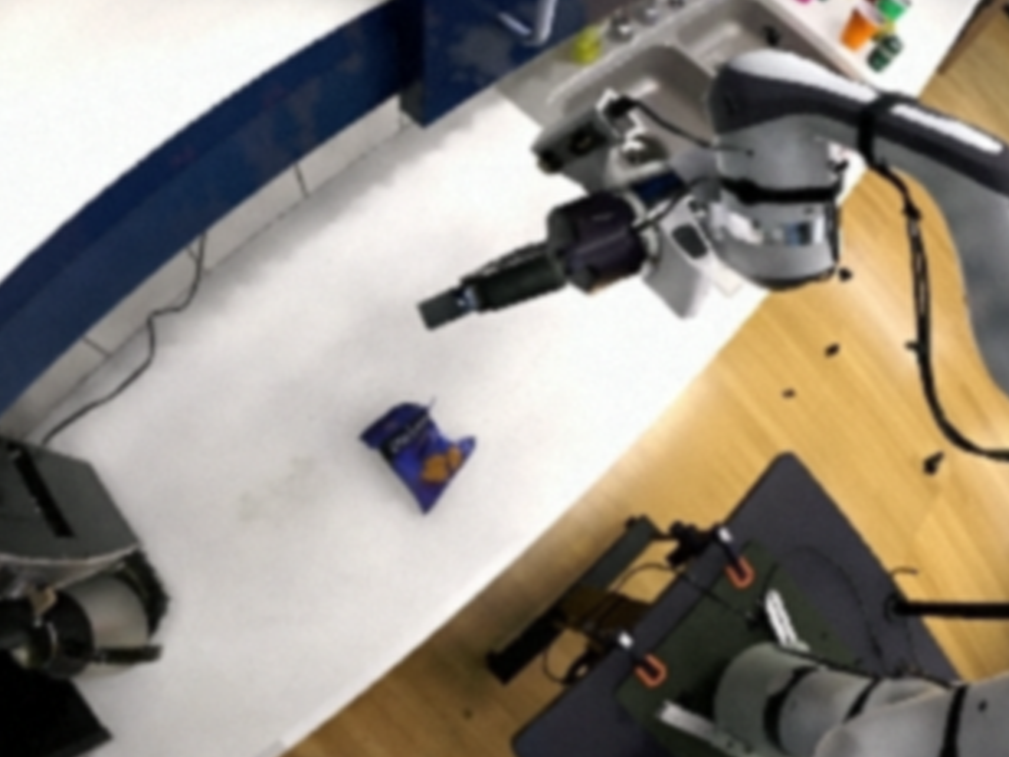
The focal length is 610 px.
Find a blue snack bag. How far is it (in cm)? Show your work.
Position in the image: (411, 453)
Opposite edges: (392, 409), (451, 478)
Size in the image = √((451 − 392)² + (478 − 409)²) = 91 px
Actual size ≈ 11.8 cm
Distance from the camera = focal length × actual size / size in the image = 610 × 11.8 / 91 = 79.1 cm
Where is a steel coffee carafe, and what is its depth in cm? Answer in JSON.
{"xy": [103, 607], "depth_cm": 67.6}
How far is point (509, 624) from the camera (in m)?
1.58
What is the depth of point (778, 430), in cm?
171.2
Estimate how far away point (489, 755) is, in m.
1.48
